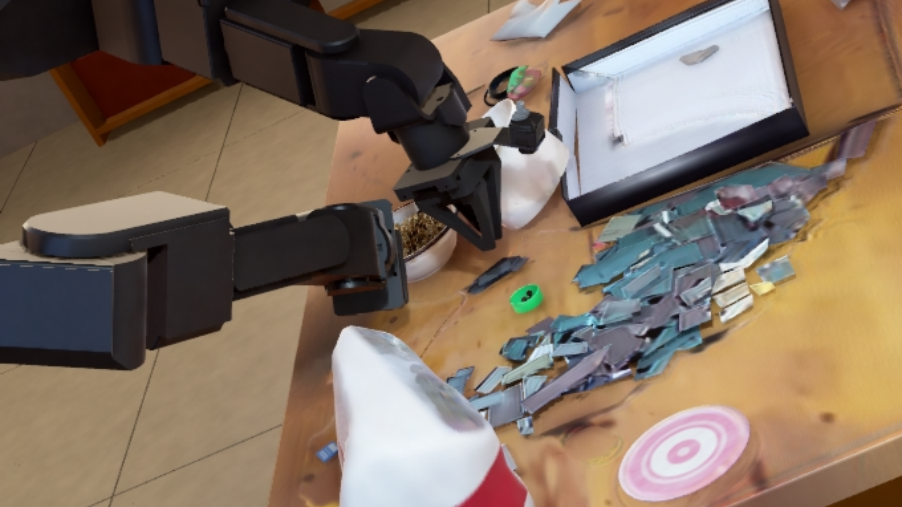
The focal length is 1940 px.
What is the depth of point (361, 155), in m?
2.27
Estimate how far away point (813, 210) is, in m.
1.67
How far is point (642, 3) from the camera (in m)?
2.25
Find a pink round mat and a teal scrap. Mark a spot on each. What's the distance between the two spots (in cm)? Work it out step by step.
Pink round mat: pixel (673, 442), depth: about 147.7 cm
Teal scrap: pixel (628, 259), depth: about 173.4 cm
Difference in the image plane: about 14.4 cm
Depth difference = 173.4 - 147.7 = 25.7 cm
Distance = sqrt(difference in the image plane^2 + depth difference^2) = sqrt(14.4^2 + 25.7^2) = 29.5 cm
